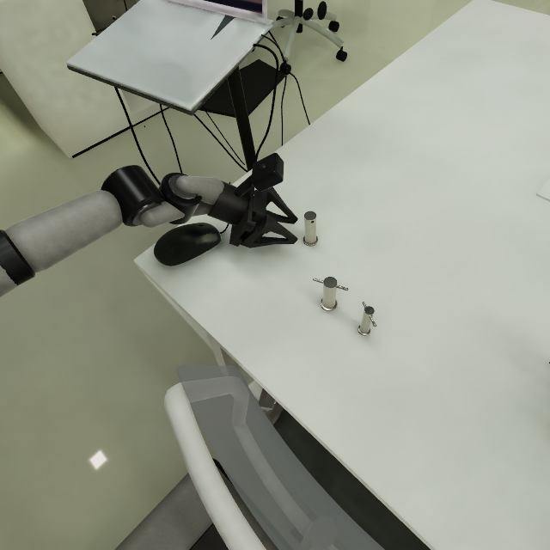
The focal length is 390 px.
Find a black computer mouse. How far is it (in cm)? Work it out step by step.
Position in the image: (182, 241)
Opposite edges: (155, 257), (215, 227)
Apparent size = √((215 - 155)² + (257 - 227)²) = 67 px
Actual size ≈ 11.3 cm
Distance from the camera = focal length × actual size / apparent size = 390 × 11.3 / 67 = 65.8 cm
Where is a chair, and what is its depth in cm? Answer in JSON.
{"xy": [322, 14], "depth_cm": 190.6}
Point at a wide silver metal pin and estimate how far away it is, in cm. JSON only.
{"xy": [311, 223], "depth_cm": 61.5}
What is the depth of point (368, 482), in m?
0.463
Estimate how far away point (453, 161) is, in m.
0.741
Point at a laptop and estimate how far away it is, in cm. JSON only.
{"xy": [188, 70], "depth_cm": 68.5}
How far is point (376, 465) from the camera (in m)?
0.472
